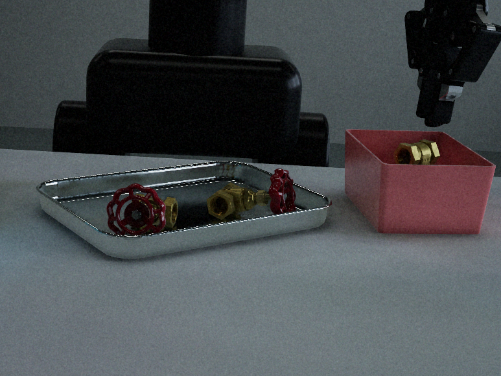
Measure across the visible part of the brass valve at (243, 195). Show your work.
Real size: about 7.8 cm
Edge pixels: (206, 202), (293, 188)
Size in pixels = sqrt((293 - 206)^2 + (202 - 188)^2) = 88 px
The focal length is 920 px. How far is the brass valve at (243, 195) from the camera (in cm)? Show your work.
Depth = focal length * real size / size in pixels = 920 * 7.8 / 88 = 81.5 cm
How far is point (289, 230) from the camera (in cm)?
80.2
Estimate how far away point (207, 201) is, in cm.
82.3
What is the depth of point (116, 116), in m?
1.124
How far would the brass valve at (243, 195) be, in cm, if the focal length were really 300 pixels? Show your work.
Depth = focal length * real size / size in pixels = 300 * 7.8 / 88 = 26.6 cm
